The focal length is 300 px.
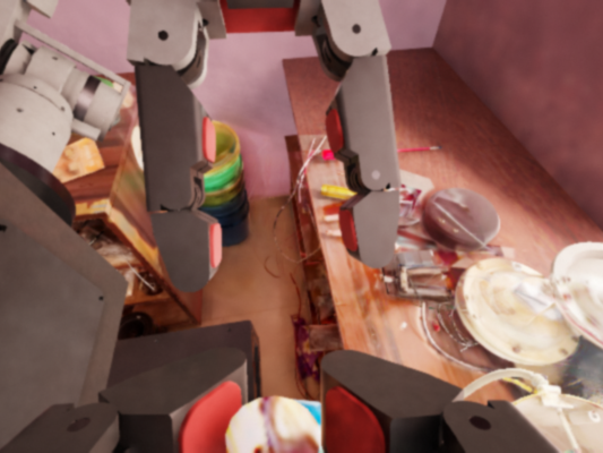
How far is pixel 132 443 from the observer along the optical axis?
0.337 feet

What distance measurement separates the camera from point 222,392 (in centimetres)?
11.8

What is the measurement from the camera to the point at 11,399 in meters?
0.21

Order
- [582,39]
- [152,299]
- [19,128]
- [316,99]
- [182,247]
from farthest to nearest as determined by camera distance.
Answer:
1. [152,299]
2. [316,99]
3. [582,39]
4. [19,128]
5. [182,247]

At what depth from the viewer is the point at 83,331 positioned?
0.29 metres

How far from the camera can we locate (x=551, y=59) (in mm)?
669

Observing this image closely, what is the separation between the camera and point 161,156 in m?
0.18

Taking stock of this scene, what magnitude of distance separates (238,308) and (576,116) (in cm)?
124.1

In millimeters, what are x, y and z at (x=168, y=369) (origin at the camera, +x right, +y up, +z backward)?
(-58, -62, -129)

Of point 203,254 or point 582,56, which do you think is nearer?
point 203,254

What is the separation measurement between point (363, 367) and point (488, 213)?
0.57 metres

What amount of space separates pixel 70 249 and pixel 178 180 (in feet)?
0.64

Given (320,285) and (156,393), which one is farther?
(320,285)

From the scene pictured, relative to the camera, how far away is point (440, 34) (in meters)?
1.06

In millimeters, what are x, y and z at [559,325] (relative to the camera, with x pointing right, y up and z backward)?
(404, -155, -456)

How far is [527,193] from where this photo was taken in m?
0.68

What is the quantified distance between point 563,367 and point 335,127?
0.55m
